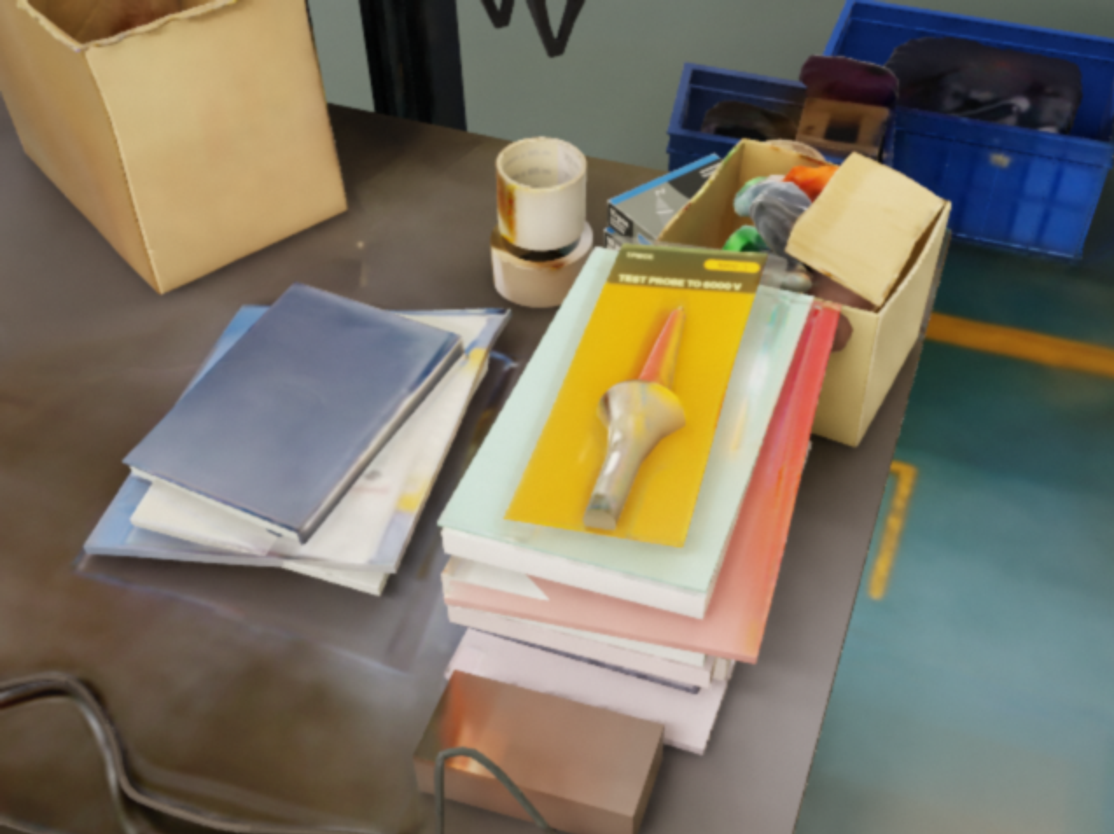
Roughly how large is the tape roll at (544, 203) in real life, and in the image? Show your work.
True span ≈ 11.0 cm
Opposite edges: (541, 136), (541, 250)
Span in the image = 250 - 136 = 114 px
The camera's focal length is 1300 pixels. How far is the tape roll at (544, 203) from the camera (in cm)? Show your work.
Distance = focal length * true span / span in the image = 1300 * 11.0 / 114 = 125.4 cm
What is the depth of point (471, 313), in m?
1.201
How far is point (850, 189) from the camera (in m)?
1.122
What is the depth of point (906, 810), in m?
1.780
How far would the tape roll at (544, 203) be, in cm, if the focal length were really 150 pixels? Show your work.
Distance = focal length * true span / span in the image = 150 * 11.0 / 114 = 14.5 cm
